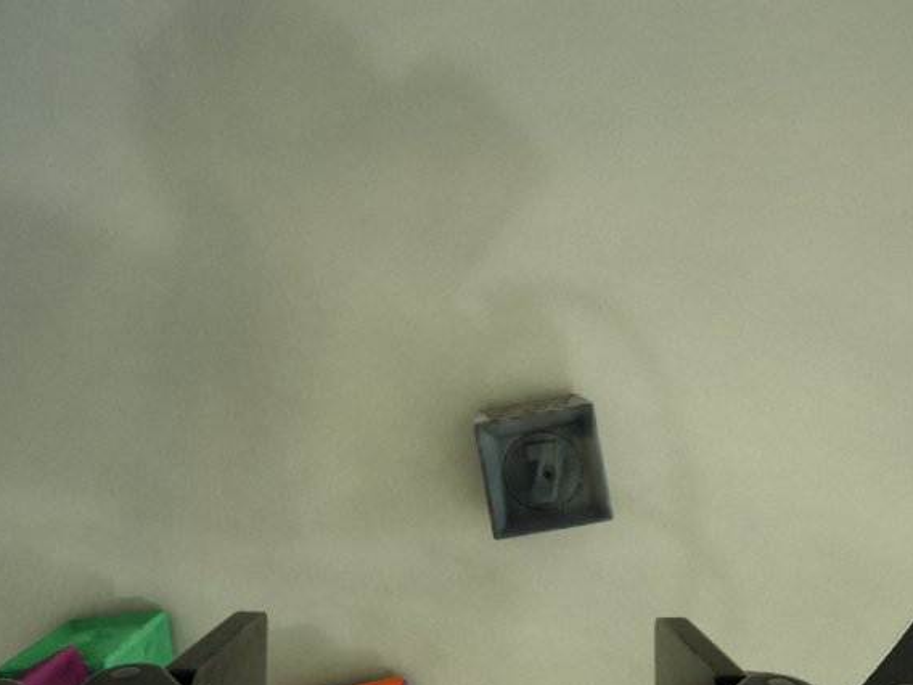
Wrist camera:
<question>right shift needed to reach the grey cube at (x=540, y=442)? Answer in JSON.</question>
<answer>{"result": true}</answer>
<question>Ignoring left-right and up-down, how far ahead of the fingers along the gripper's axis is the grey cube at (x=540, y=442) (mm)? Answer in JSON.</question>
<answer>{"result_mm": 131}</answer>
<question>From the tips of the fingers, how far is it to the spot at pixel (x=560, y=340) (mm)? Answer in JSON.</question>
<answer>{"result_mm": 206}</answer>
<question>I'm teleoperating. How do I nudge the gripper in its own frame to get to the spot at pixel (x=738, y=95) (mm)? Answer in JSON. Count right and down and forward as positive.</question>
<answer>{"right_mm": 139, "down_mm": -221, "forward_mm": 162}</answer>
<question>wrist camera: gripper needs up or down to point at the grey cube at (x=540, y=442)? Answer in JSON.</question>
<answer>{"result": "up"}</answer>
